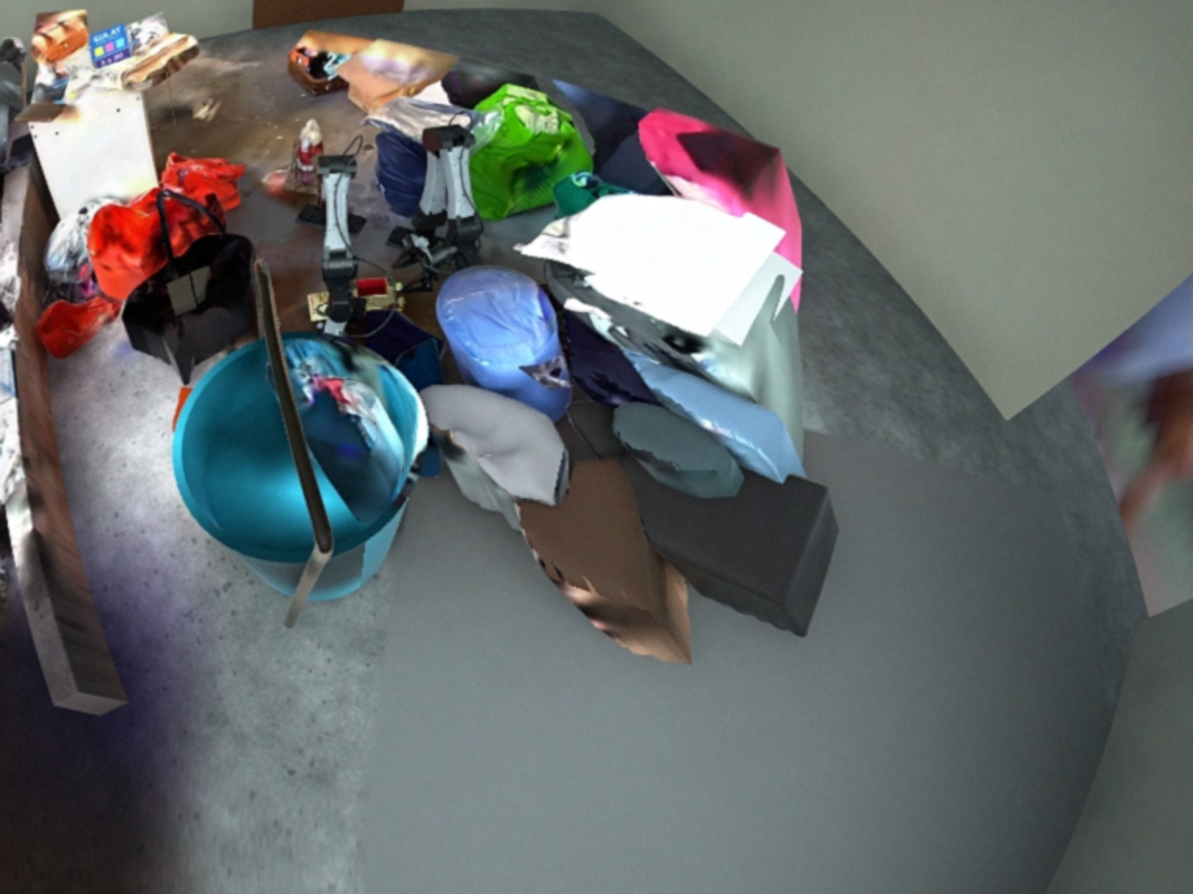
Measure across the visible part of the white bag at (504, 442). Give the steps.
Physical size ≈ 23.6 cm
Edge pixels: (452, 470), (549, 419)
Size in the image = √((549 − 452)² + (470 − 419)²) = 110 px
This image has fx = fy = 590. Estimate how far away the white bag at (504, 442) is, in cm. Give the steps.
Distance = focal length × physical size ÷ size in the image = 590 × 23.6 ÷ 110 = 126.6 cm
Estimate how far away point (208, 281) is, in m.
1.192
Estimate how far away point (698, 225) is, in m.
1.378
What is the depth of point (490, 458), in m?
1.127
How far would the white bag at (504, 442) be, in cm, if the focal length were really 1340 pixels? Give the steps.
Distance = focal length × physical size ÷ size in the image = 1340 × 23.6 ÷ 110 = 287.5 cm
